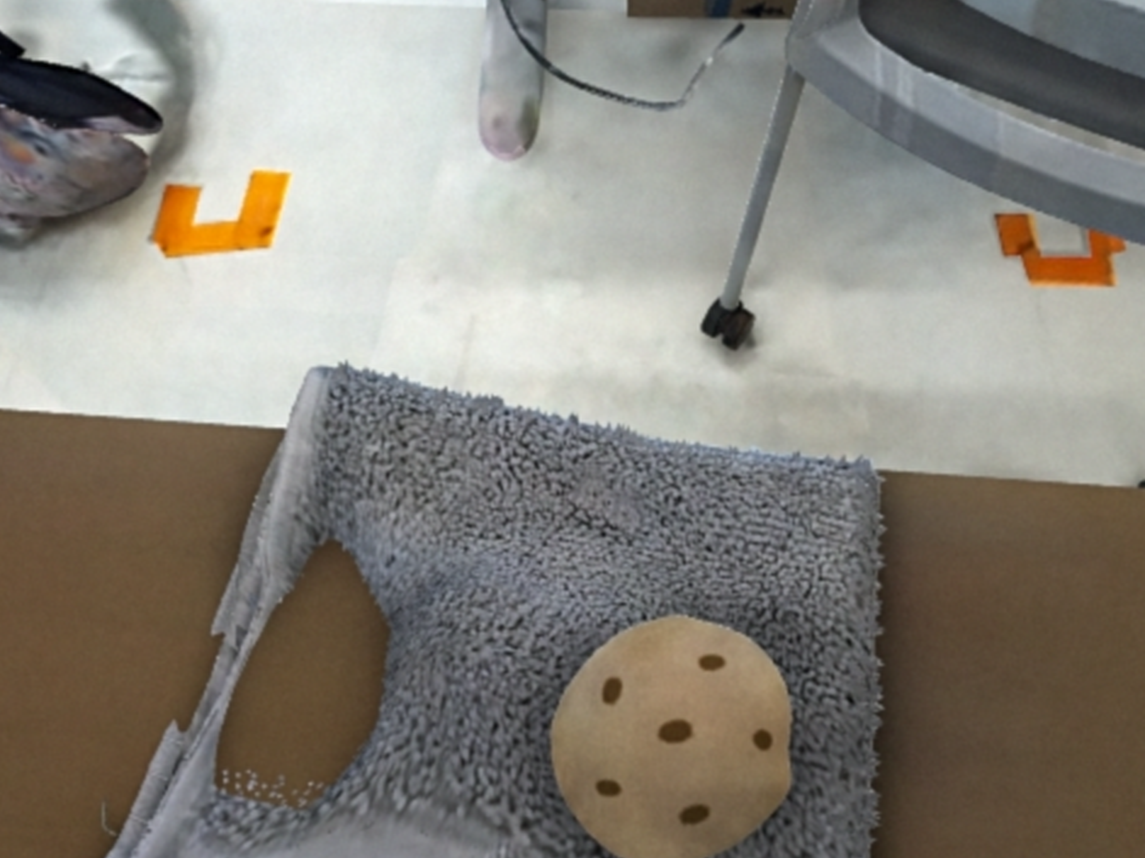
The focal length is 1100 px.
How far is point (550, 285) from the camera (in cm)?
135.3
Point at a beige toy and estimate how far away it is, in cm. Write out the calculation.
Pixel: (664, 747)
Opposite edges: (586, 830), (765, 651)
Span in the image = sqrt((765 - 586)^2 + (830 - 651)^2) = 253 px
Real span: about 5.5 cm
Depth = focal length * real span / span in the image = 1100 * 5.5 / 253 = 23.9 cm
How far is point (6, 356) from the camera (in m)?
1.287
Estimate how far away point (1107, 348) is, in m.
1.317
